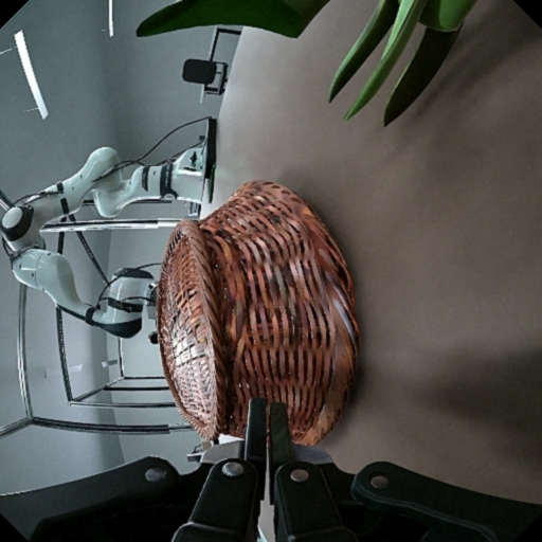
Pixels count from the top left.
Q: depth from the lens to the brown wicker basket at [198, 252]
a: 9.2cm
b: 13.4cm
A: b: 13.4cm
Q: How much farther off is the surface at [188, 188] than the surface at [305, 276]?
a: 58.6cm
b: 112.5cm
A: a: 58.6cm
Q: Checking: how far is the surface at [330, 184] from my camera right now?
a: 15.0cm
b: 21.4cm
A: a: 15.0cm
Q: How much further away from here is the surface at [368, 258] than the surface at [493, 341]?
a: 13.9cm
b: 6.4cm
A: b: 6.4cm
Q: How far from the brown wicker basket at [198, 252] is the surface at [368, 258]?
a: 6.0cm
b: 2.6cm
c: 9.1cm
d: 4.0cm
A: c: 9.1cm
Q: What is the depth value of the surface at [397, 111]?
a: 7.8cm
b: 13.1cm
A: a: 7.8cm
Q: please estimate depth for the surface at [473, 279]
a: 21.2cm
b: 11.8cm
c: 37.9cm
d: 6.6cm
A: d: 6.6cm
